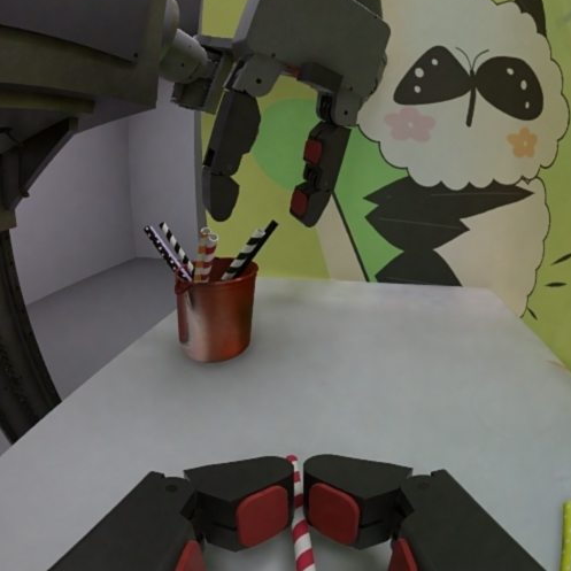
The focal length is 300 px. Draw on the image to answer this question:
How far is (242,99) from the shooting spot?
0.821 feet

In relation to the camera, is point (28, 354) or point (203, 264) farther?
point (28, 354)

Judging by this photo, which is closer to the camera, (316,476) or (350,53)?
(316,476)

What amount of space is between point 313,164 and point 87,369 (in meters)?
1.710

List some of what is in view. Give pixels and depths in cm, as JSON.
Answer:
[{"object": "dark green striped straw", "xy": [231, 274], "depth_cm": 31.2}, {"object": "red container", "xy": [221, 317], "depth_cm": 32.2}]

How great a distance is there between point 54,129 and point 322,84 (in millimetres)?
283

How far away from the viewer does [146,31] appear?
0.221 metres

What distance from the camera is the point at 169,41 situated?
0.278 meters

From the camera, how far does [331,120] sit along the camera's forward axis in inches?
12.74

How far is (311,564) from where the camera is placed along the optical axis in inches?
3.87

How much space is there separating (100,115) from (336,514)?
0.421 meters

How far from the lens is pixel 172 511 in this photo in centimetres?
9.1

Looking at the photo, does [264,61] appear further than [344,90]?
No

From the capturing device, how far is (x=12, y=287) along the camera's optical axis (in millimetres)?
326

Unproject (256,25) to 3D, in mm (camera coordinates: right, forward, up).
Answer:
(-30, 204, 245)

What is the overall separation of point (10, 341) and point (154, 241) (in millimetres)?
336

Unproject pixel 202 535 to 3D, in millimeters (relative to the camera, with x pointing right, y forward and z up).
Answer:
(-42, 108, -126)

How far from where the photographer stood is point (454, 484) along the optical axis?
0.099 metres
